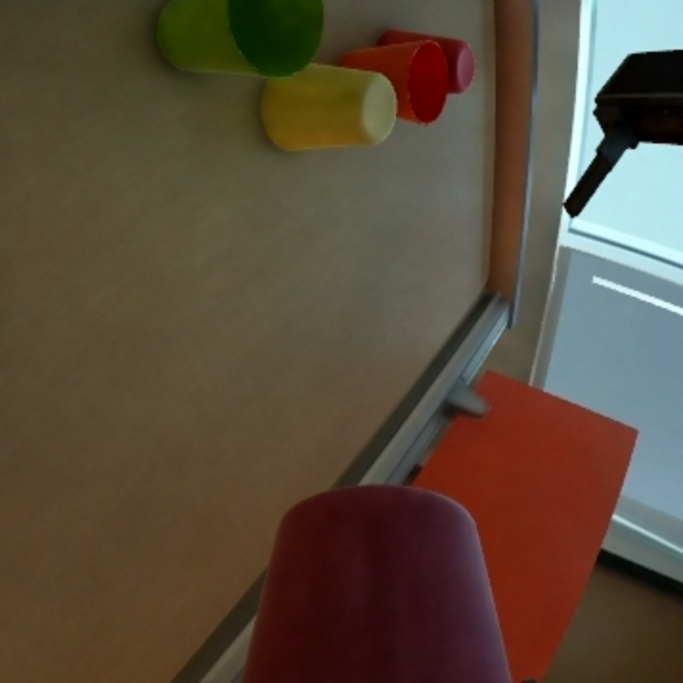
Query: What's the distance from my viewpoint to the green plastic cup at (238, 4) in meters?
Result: Close to 0.253m.
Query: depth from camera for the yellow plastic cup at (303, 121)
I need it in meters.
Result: It's 0.324m away.
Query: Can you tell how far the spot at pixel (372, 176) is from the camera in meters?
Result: I'd say 0.486m.
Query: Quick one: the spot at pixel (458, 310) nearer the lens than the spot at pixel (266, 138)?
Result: No.
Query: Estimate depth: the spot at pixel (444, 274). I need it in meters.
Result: The camera is 0.736m from the spot at pixel (444, 274).
